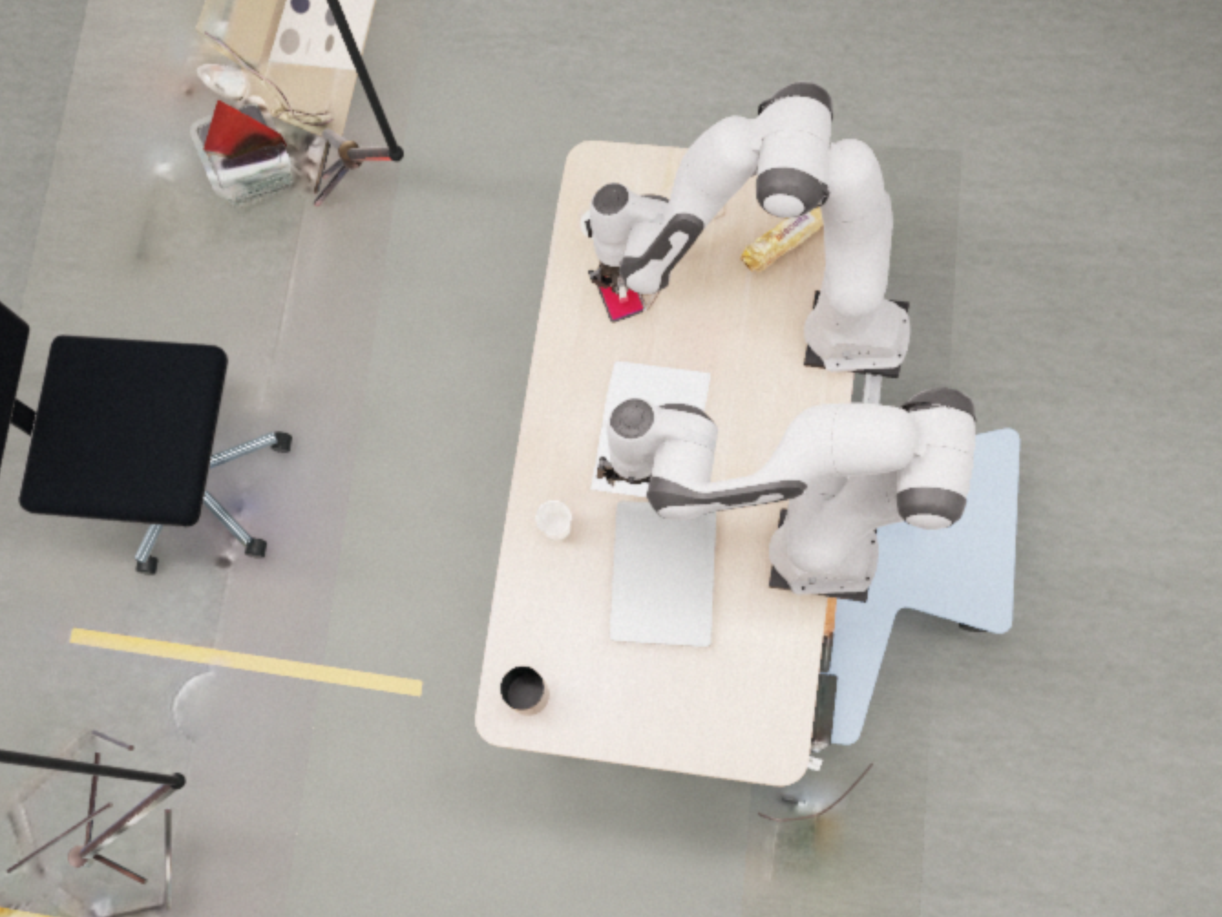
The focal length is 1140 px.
Operator: I'm wondering whether the white basket at pixel x=225, y=141 is less wide than 1.8 feet.
Robot: Yes
Operator: Please tell me the depth of the white basket at pixel x=225, y=141 as seen from the camera. Answer in feet. Digits only.
Robot: 10.9
